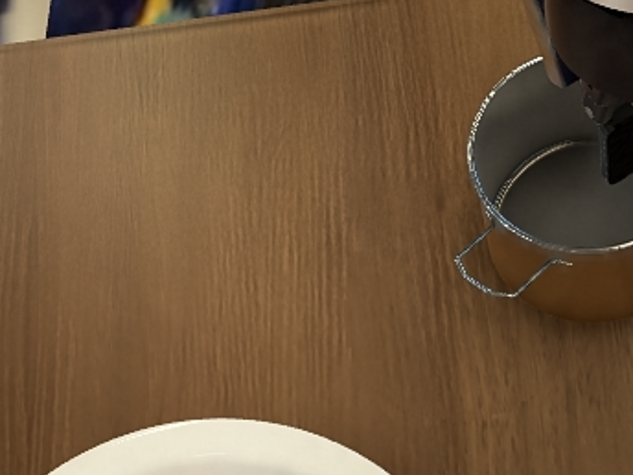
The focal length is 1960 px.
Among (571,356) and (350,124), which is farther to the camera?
(350,124)

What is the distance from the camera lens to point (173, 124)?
0.867 meters

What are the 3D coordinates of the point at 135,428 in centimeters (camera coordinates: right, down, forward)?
(-7.4, 7.8, 80.0)

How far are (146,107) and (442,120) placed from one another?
13.3 cm

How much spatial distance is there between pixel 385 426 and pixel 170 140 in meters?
0.170

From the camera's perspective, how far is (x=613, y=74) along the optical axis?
1.908 ft

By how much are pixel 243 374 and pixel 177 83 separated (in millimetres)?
148

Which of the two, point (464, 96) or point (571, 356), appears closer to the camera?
point (571, 356)

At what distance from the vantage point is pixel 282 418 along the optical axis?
0.792m

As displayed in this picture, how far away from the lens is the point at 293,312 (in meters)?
0.814

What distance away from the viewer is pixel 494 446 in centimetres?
77.2

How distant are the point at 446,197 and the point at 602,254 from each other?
10.8cm

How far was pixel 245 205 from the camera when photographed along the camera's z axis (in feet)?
2.762

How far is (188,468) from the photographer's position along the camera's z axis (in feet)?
2.362

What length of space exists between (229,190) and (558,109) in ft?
0.480

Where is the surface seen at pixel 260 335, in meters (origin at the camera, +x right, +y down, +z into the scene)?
(-0.023, 0.041, 0.811)

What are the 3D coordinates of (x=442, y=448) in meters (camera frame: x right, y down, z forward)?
(0.050, 0.083, 0.775)

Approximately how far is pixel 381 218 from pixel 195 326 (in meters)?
0.091

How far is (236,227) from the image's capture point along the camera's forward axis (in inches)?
32.97

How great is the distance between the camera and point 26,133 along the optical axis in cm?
87.8
